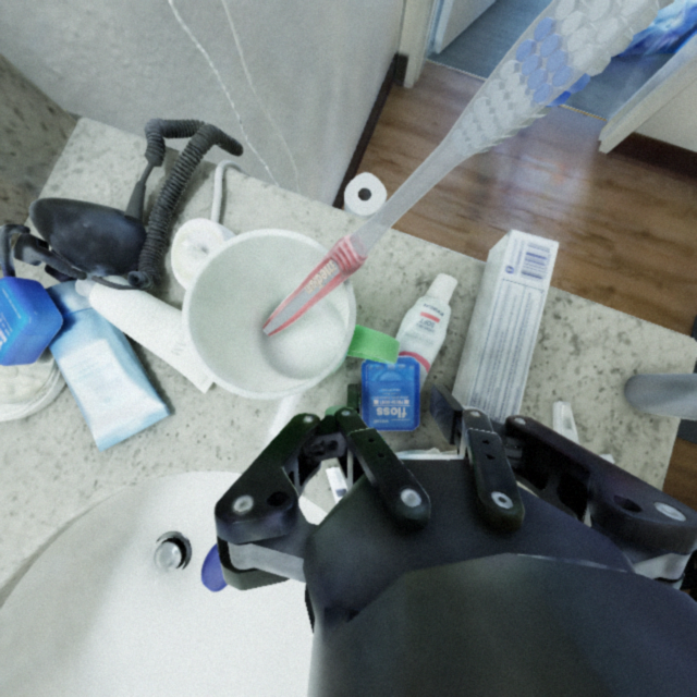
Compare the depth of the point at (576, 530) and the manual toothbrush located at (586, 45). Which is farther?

The point at (576, 530)

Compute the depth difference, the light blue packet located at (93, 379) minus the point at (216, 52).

-5.8 inches

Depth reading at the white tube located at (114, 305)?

6.4 inches

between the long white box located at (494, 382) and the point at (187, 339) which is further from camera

The long white box located at (494, 382)

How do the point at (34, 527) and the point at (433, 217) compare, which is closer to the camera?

The point at (34, 527)

